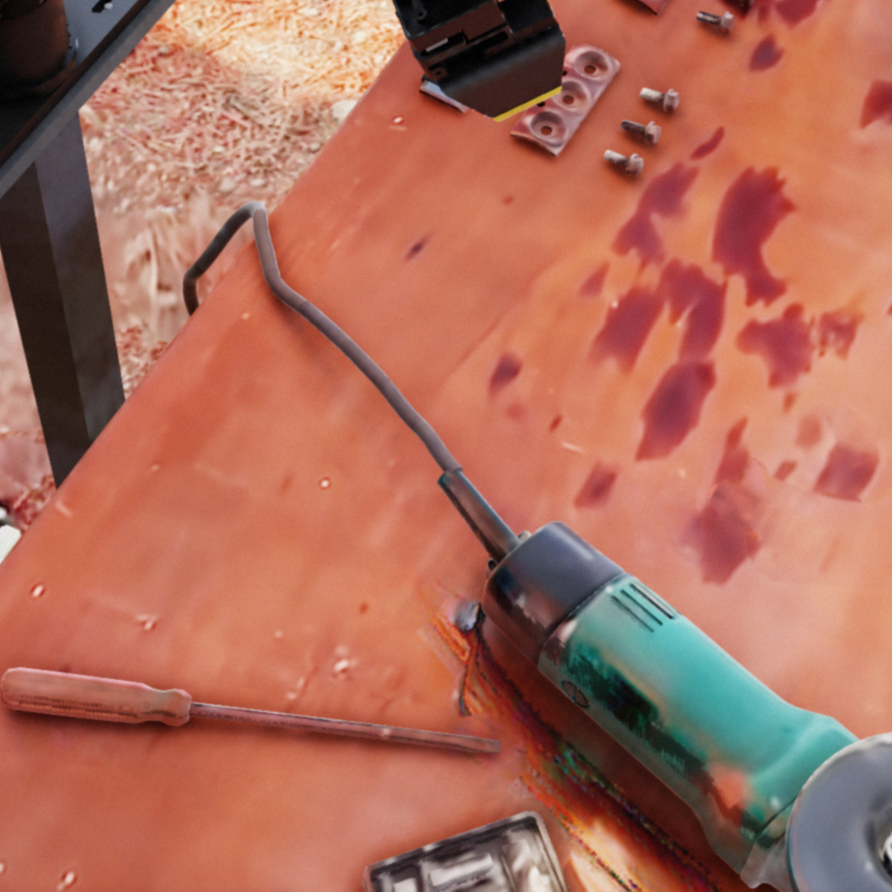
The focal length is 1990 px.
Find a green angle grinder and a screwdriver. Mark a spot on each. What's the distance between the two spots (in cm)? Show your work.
Green angle grinder: at (688, 716), depth ≈ 85.5 cm
Screwdriver: at (46, 692), depth ≈ 88.4 cm
Offset across the image ≈ 28.1 cm
Depth offset = 88.4 - 85.5 = 2.9 cm
Straight-line distance = √(offset across the image² + depth offset²) = √(28.1² + 2.9²) = 28.2 cm
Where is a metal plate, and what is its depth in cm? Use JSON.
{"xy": [605, 70], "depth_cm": 112.0}
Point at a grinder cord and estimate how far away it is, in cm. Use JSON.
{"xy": [427, 433], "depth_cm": 93.7}
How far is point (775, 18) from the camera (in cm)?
115.4
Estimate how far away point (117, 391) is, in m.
1.359
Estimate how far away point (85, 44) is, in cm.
107.7
